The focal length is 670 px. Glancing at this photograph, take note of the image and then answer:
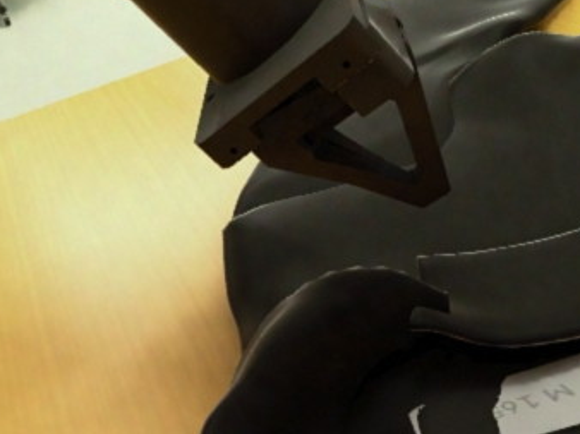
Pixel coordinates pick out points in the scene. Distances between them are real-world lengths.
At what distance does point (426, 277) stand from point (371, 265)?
37 mm

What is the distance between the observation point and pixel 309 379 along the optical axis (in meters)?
0.25

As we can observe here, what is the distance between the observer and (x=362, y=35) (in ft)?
0.63

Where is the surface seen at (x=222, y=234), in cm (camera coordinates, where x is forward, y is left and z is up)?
(36.6, 3.7, -0.9)

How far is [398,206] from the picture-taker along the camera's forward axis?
354 mm

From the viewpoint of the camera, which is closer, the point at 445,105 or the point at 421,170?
the point at 421,170

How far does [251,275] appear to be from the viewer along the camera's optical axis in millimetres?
328

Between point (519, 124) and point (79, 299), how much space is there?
0.838 ft

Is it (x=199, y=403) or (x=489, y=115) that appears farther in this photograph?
(x=489, y=115)

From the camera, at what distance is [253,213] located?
1.177ft

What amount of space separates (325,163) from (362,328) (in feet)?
0.20

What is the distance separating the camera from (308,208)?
0.36m

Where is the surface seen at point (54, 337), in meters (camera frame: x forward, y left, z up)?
(0.330, 0.118, -0.060)

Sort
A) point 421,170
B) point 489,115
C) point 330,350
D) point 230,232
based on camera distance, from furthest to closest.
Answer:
point 489,115
point 230,232
point 421,170
point 330,350

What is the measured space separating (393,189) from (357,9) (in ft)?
0.31

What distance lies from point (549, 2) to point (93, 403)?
0.43 m

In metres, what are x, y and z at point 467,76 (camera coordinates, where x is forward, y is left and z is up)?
(0.421, -0.106, 0.086)

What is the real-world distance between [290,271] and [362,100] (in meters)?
0.14

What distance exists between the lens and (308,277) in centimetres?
32.0

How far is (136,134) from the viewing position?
474 millimetres

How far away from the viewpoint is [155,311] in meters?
0.34

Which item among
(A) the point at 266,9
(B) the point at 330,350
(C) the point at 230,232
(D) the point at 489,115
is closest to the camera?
(A) the point at 266,9

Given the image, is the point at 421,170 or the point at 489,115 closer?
the point at 421,170
